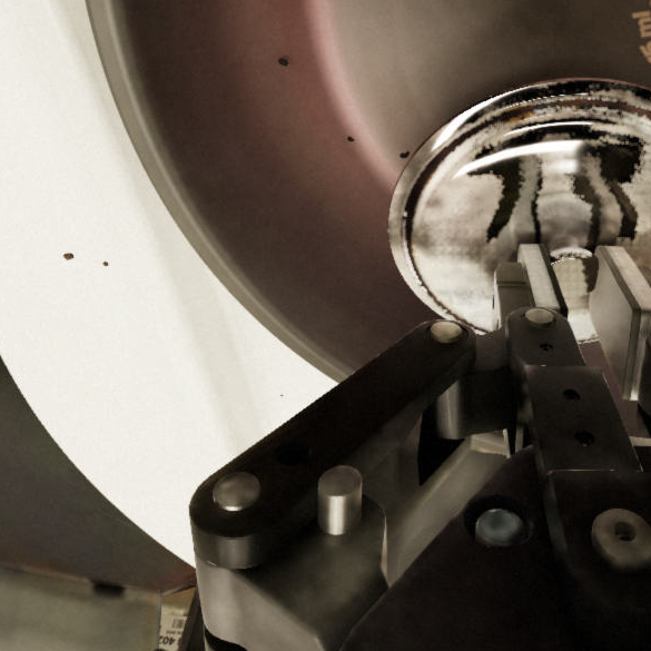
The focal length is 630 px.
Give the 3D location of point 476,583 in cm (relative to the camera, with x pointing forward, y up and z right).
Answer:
(7.7, -2.8, 1.8)

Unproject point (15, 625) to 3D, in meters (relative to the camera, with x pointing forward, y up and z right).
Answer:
(1.179, -0.422, -0.443)

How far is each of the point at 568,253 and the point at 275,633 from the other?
0.105 metres

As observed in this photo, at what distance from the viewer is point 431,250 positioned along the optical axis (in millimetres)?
169

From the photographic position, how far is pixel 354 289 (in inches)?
8.42

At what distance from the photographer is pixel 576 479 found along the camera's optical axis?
7.6 cm

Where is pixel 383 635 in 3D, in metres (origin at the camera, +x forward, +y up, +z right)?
(0.074, -0.030, 0.007)

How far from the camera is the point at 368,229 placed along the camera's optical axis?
215 mm

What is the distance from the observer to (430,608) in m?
0.075

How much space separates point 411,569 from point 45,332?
27.5 cm

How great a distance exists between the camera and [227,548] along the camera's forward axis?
0.281 ft

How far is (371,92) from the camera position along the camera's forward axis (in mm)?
185

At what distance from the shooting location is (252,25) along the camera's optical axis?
16.2 cm

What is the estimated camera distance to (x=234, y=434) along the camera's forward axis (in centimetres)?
31.4
